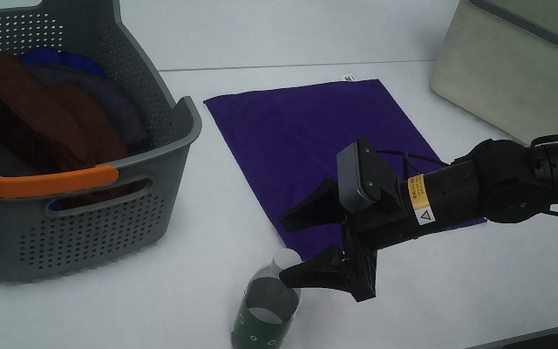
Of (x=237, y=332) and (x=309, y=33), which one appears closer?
(x=237, y=332)

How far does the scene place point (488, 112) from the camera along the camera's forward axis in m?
1.316

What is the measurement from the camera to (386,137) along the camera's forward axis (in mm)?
1240

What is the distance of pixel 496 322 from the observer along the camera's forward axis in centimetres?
102.1

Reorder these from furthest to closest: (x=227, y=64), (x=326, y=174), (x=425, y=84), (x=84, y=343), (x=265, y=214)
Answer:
(x=425, y=84)
(x=227, y=64)
(x=326, y=174)
(x=265, y=214)
(x=84, y=343)

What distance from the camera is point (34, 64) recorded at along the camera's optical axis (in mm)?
1048

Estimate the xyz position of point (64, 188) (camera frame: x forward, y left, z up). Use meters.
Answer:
(0.769, 0.215, -0.014)

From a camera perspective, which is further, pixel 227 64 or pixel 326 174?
pixel 227 64

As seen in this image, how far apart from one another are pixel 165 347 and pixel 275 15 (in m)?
0.744

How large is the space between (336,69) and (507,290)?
0.492m

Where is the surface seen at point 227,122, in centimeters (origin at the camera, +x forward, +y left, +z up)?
(117.2, 7.9, 7.9)

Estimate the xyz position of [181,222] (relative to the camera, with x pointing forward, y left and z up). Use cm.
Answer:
(101.3, 12.8, -6.3)

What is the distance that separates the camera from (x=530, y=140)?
130.4cm

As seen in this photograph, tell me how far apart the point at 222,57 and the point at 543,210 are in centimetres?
70.7

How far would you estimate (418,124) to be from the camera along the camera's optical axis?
1289 mm

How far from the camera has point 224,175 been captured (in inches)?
43.02

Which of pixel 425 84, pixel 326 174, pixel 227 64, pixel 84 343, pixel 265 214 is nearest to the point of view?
pixel 84 343

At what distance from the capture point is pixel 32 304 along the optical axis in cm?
87.4

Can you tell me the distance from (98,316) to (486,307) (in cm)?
50.9

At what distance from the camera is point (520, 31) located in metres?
1.200

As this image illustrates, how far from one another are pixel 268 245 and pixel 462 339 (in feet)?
0.912

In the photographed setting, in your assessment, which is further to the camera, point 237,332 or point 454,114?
point 454,114

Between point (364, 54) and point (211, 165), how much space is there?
0.440 meters
